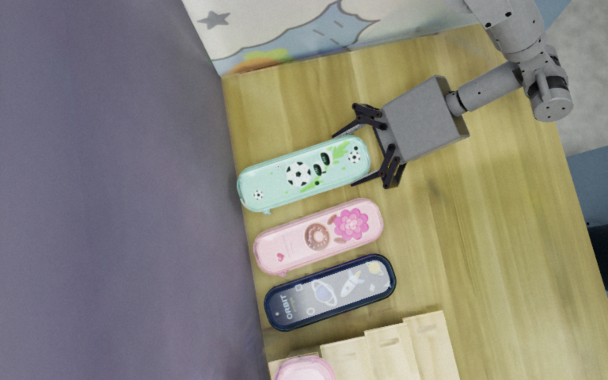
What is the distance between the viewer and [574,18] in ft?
5.717

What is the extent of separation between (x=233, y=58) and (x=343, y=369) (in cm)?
54.0

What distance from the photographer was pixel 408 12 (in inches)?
36.65

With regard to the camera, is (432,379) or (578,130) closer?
(432,379)

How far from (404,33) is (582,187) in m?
0.735

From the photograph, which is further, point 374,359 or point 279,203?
point 279,203

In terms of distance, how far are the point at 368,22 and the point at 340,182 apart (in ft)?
0.917

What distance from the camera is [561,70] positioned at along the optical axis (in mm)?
679

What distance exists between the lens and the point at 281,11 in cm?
84.2

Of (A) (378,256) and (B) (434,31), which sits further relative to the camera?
(B) (434,31)

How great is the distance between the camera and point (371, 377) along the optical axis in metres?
0.749

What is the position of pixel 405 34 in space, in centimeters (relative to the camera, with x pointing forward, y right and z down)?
(100.9, 18.5, -28.3)

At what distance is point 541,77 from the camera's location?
0.664m

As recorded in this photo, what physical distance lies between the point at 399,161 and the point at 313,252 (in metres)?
0.207

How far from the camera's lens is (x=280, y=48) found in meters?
0.957

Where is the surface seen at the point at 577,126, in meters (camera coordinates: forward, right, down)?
(1.693, 0.835, -0.195)

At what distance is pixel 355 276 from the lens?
35.33 inches

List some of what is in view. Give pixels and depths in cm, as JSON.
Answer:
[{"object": "mint green pencil case", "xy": [294, 175], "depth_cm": 88.6}, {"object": "pink pencil case", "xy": [332, 241], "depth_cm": 90.9}, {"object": "dark blue pencil case", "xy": [316, 288], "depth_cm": 89.9}]
